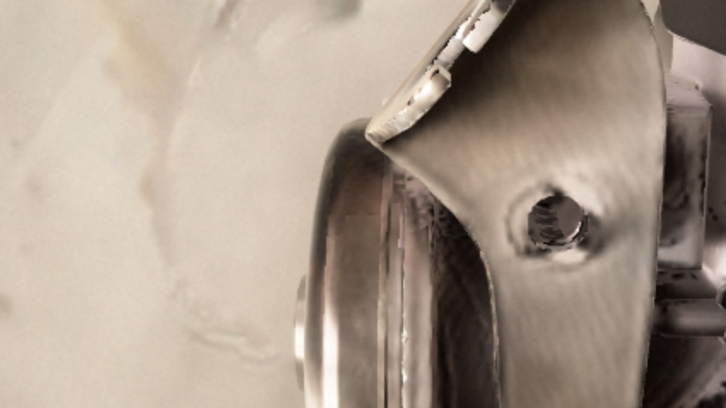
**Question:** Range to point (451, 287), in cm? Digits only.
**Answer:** 14.5

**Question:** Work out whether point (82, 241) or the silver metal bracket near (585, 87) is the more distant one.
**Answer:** point (82, 241)

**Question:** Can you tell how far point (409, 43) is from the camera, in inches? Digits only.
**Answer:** 8.2

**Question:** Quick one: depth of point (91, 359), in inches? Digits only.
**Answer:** 8.0

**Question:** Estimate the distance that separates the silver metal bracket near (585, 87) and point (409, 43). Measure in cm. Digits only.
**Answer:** 9.3

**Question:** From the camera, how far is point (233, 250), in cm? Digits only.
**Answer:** 20.5

